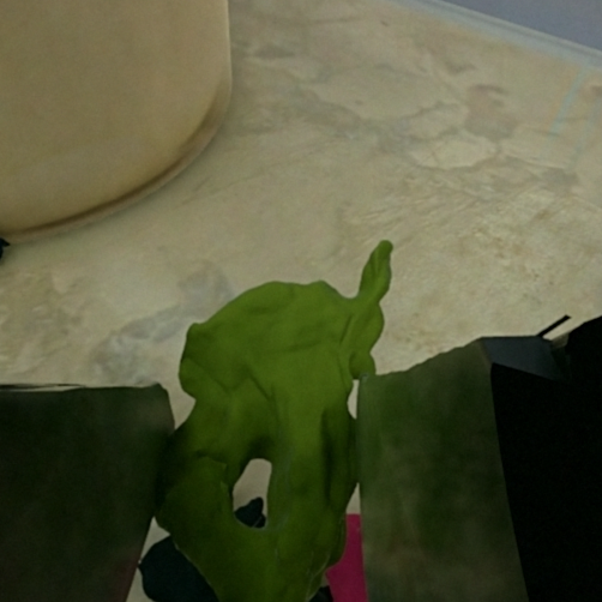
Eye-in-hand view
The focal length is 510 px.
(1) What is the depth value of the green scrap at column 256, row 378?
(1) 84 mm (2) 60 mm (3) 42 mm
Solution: 1
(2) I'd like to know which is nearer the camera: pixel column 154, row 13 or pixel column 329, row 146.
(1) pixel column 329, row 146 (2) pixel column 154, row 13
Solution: 2
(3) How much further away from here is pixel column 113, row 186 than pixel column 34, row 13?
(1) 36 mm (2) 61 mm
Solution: 2
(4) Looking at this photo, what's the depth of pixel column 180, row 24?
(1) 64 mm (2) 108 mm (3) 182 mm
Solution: 3
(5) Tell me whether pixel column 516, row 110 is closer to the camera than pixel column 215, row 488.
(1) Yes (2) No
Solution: 2
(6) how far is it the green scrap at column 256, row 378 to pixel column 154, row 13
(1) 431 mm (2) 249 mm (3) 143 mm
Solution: 3
